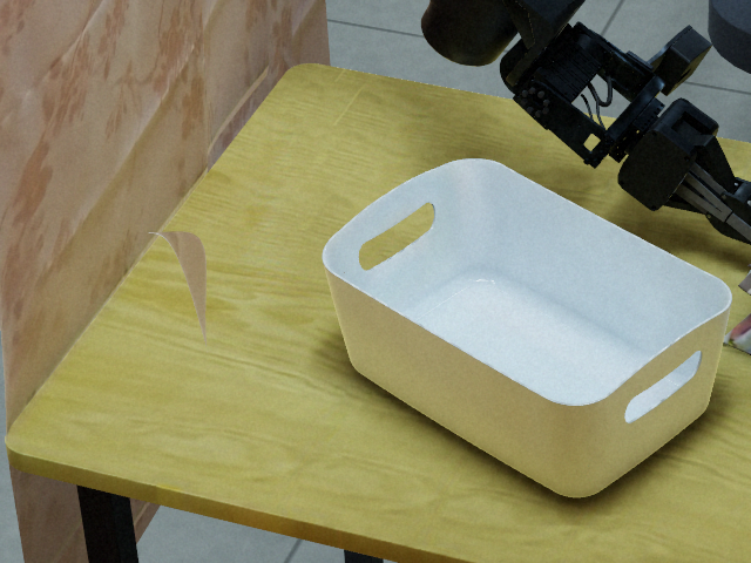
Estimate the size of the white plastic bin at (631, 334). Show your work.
Actual span ≈ 33.2 cm
Edge pixels: (340, 228), (697, 417)
Span in pixels = √((697 − 340)² + (417 − 228)²) = 404 px
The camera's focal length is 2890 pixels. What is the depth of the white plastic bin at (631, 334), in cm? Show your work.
Distance from the camera = focal length × actual span ÷ span in pixels = 2890 × 33.2 ÷ 404 = 237.5 cm
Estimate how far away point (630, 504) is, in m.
2.270
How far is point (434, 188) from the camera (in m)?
2.437
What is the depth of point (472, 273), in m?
2.498
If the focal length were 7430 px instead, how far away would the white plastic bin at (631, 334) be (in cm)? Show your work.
Distance from the camera = focal length × actual span ÷ span in pixels = 7430 × 33.2 ÷ 404 = 610.6 cm
